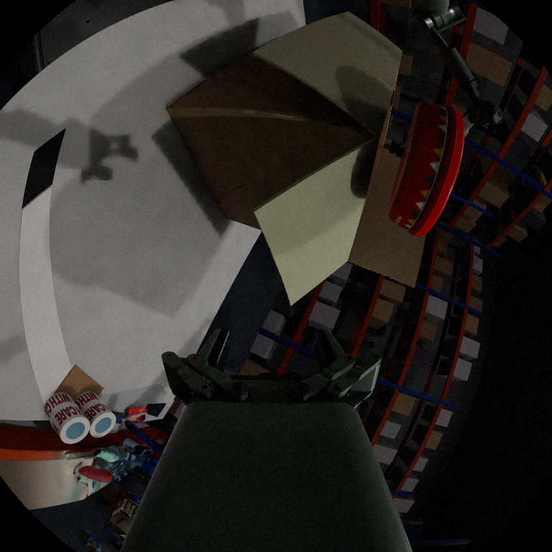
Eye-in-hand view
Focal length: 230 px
- Distance and direction, both horizontal and vertical, from the gripper's aim to the red round tin near [416, 175]? No need to be exact.
- 18 cm right, then 17 cm up.
- Which direction along each gripper axis, and how far, to get the fingertips on the large cardboard box near [283, 126]? No need to be exact.
- 2 cm right, then 28 cm up, then 21 cm forward.
- In this wrist-cam shot, is the spot at pixel [252, 114] right of the fingers?
- No.
- Would a move to the left bring the gripper in line with the spot at pixel [312, 181]?
- No.
- How far forward, along the gripper's axis, is the red round tin near [416, 175] from the tips of the jaws? No need to be exact.
- Around 7 cm.
- From where the fingers are now, what move reaches the spot at pixel [279, 258]? Give all three directions. No need to be exact.
- 1 cm right, then 4 cm up, then 20 cm forward.
- wrist view, fingers at the spot at pixel [252, 114], up or down?
- Up.
